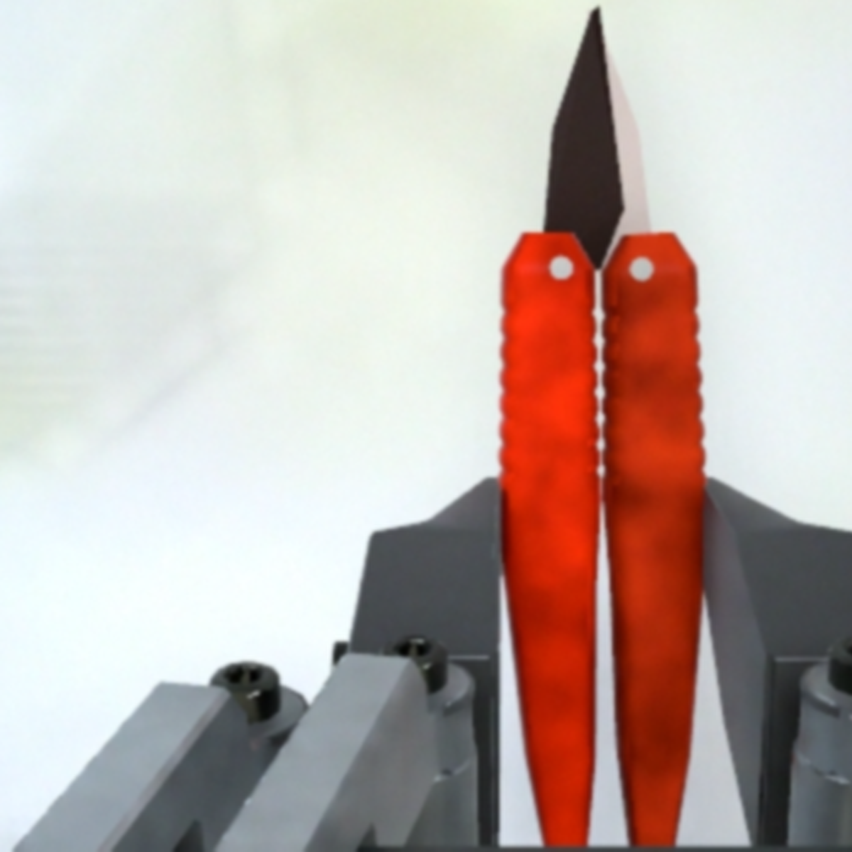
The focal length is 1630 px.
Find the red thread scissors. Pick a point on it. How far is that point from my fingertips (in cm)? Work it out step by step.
Where the fingertips would meet: pixel (598, 509), depth ≈ 19.5 cm
Red thread scissors: pixel (623, 253), depth ≈ 18.3 cm
Forward = object depth − fingertip depth = 18.3 − 19.5 = -1.2 cm
Right of the fingertips ≈ 0.2 cm
Down from the fingertips ≈ -2.9 cm
Distance = √(forward² + right² + down²) = √((-1.2)² + 0.2² + (-2.9)²) = 3.1 cm
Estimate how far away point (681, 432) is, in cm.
18.3
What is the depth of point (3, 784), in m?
0.258
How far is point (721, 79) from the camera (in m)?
0.234
